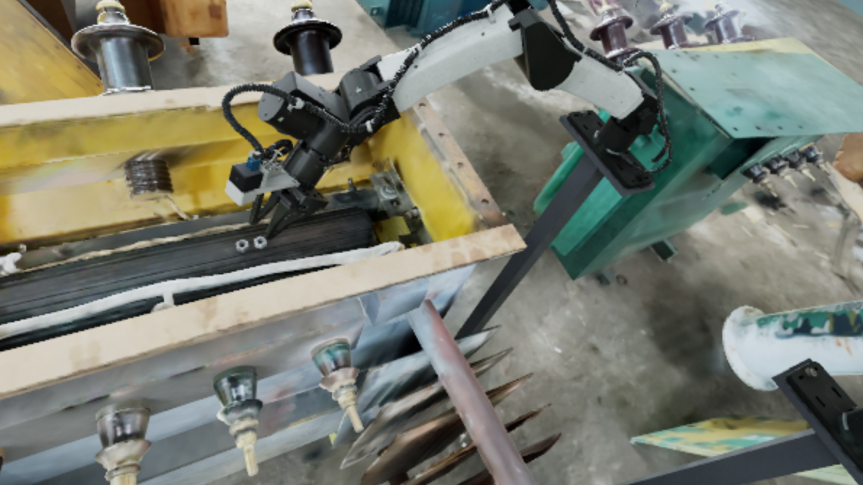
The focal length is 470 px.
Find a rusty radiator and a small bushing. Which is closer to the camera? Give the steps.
Rusty radiator: at (427, 386), depth ≈ 70.2 cm
Small bushing: at (242, 395), depth ≈ 53.9 cm
Compare the depths: 53.9 < 70.2
Answer: small bushing
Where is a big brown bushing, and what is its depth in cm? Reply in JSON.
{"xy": [309, 45], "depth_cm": 87.8}
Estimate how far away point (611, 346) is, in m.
1.768
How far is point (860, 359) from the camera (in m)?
1.245
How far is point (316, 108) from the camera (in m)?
0.580
